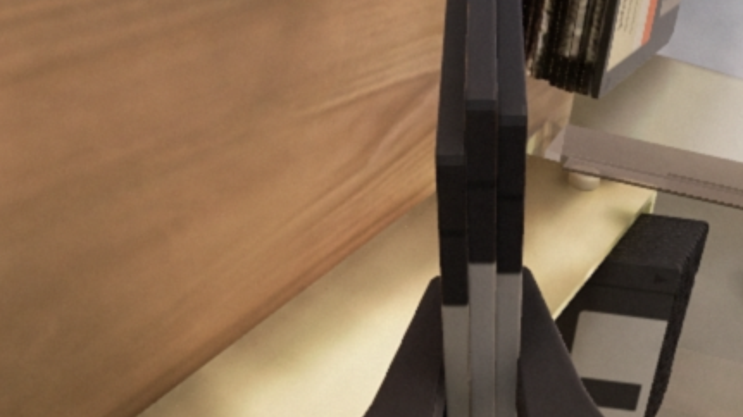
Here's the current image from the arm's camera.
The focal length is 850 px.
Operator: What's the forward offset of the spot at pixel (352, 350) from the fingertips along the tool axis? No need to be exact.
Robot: 6 centimeters
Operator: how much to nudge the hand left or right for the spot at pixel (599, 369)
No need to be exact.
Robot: right 4 centimeters
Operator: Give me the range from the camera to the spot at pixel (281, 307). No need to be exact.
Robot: 25 centimeters
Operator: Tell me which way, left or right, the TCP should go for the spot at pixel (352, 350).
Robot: left
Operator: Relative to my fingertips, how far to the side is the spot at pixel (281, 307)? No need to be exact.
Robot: left 6 centimeters
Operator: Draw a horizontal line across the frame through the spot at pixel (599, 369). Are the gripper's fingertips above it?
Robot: yes
